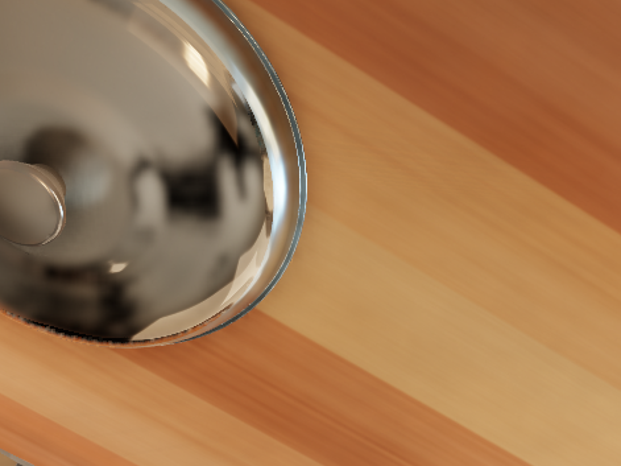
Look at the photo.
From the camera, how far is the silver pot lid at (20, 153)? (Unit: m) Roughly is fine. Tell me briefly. Approximately 0.17 m.
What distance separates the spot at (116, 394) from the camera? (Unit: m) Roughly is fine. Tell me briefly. Around 0.22 m.
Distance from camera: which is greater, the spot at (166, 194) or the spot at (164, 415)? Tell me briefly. Probably the spot at (164, 415).
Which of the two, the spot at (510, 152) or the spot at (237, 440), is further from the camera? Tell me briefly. My answer is the spot at (237, 440).
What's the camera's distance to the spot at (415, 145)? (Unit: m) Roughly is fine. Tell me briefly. Close to 0.17 m.
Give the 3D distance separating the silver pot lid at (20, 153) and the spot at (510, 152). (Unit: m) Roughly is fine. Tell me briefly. 0.09 m
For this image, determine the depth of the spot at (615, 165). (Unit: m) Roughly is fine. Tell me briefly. I'd estimate 0.16 m.
